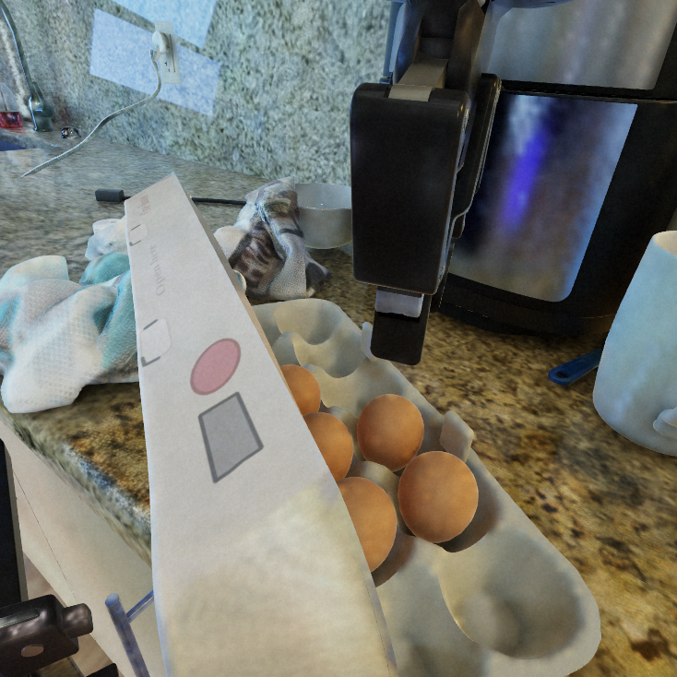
In camera coordinates, the egg at column 391, row 439 has a depth of 221 millimetres.
In camera coordinates, the patterned cloth at column 271, row 199 has a depth of 473 millimetres.
In camera coordinates, point column 337, row 505 has a depth of 72 millimetres.
In camera coordinates, the blue utensil at column 578, row 367 has a depth of 352 millimetres.
In camera coordinates, the soap bottle at column 9, row 106 has a depth of 1234 millimetres.
In camera coordinates, point column 86, row 122 has a depth of 1196 millimetres.
Of the two, point column 33, row 41 and point column 631, row 284, the farther is point column 33, row 41.
